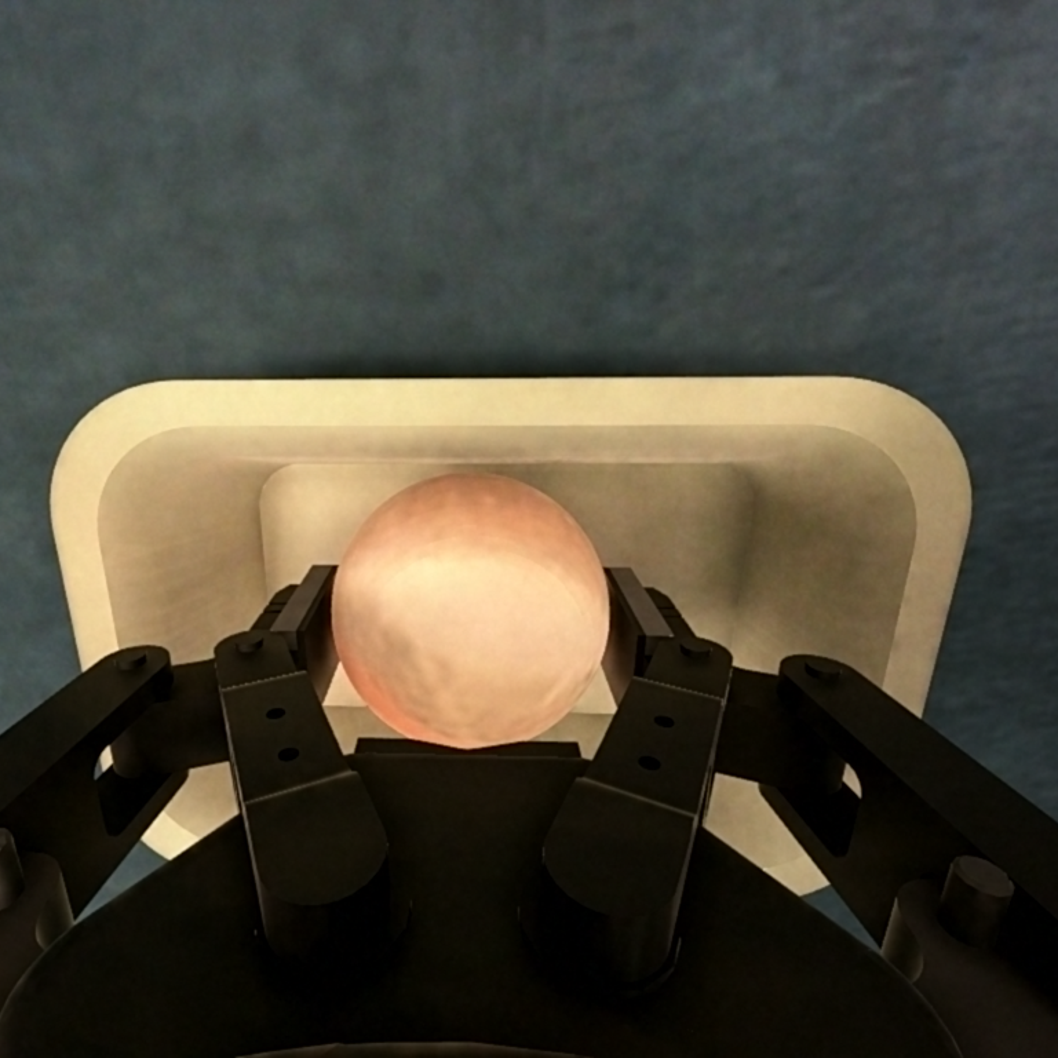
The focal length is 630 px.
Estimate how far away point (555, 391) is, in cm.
12.1
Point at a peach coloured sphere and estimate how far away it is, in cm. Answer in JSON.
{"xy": [459, 634], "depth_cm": 11.7}
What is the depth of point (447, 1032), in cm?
5.1
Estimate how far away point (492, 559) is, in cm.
11.9
